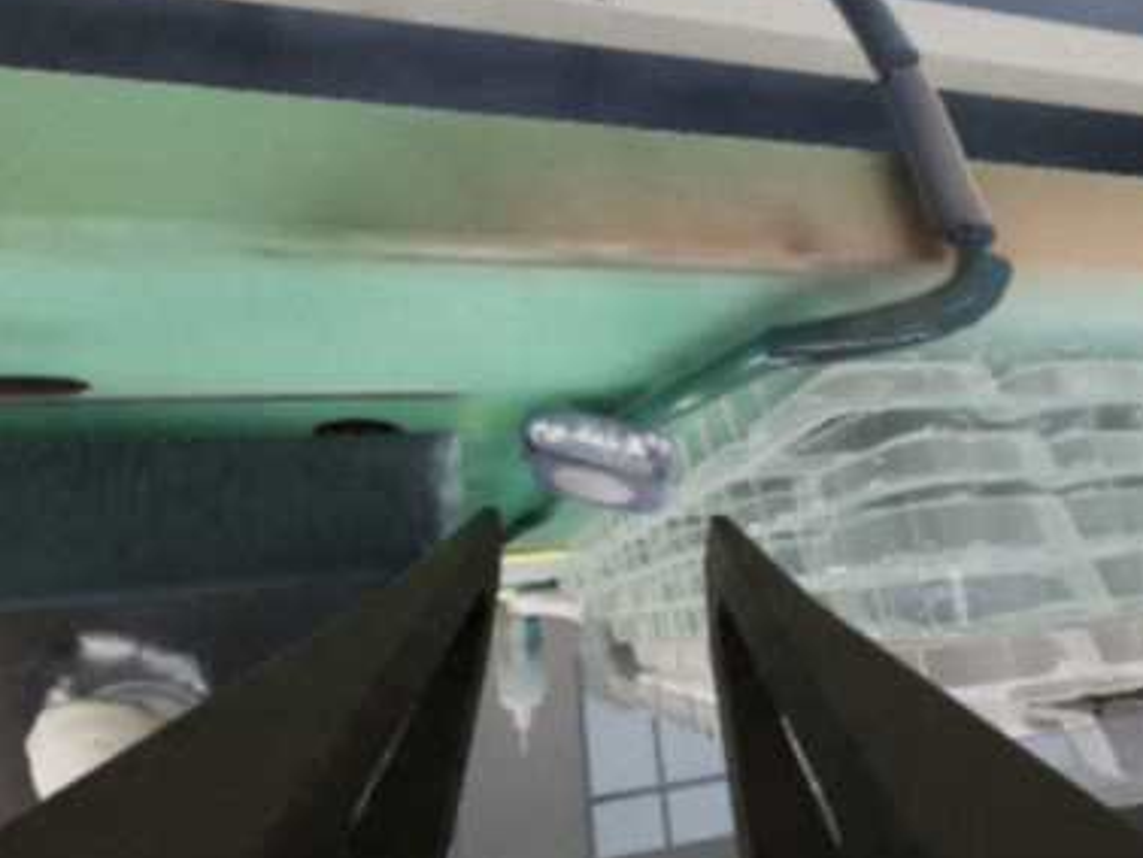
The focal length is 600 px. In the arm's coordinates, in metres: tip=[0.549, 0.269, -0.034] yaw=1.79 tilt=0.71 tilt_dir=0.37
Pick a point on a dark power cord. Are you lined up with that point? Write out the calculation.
Dark power cord: at (886, 53)
Spot straight below the gripper: (587, 367)
Gap right in the picture ≈ 0.063 m
Gap up in the picture ≈ 0.037 m
Picture right, in the arm's axes = (cos(yaw), sin(yaw)) = (cos(1.79), sin(1.79)) = (-0.217, 0.976)
Picture up, in the arm's axes = (-sin(yaw), cos(yaw)) = (-0.976, -0.217)
Move = gap right × picture right + gap up × picture up = 0.063 × (-0.217, 0.976) + 0.037 × (-0.976, -0.217) = (-0.050, 0.053) m
Goal = tip + move = (0.549, 0.269) + (-0.050, 0.053) = (0.499, 0.322) m
Length of the move = √((-0.050)² + 0.053²) = 0.073 m
Lined up (within 0.02 m)? 0.073 ≥ 0.02, so no
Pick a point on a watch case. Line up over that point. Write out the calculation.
Watch case: at (595, 444)
Spot straight below the gripper: (587, 367)
Gap right in the picture ≈ 0.001 m
Gap up in the picture ≈ -0.015 m
Picture right, in the arm's axes = (cos(yaw), sin(yaw)) = (cos(1.79), sin(1.79)) = (-0.217, 0.976)
Picture up, in the arm's axes = (-sin(yaw), cos(yaw)) = (-0.976, -0.217)
Move = gap right × picture right + gap up × picture up = 0.001 × (-0.217, 0.976) + (-0.015) × (-0.976, -0.217) = (0.014, 0.004) m
Goal = tip + move = (0.549, 0.269) + (0.014, 0.004) = (0.563, 0.273) m
Length of the move = √(0.014² + 0.004²) = 0.015 m
Lined up to begin with (within 0.02 m)? 0.015 < 0.02, so yes
